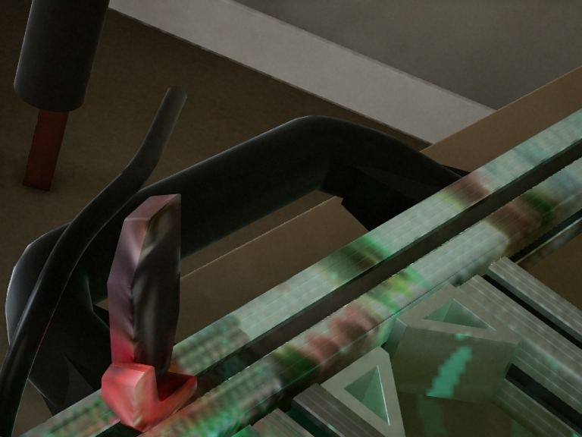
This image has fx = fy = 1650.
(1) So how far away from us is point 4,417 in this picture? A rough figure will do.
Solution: 52 cm.
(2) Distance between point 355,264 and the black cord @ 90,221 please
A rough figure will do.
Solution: 13 cm.
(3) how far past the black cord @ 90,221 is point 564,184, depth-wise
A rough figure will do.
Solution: 18 cm.
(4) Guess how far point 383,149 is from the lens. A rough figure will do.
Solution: 71 cm.
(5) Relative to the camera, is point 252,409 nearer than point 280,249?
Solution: Yes.
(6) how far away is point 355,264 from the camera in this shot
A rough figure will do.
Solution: 64 cm.
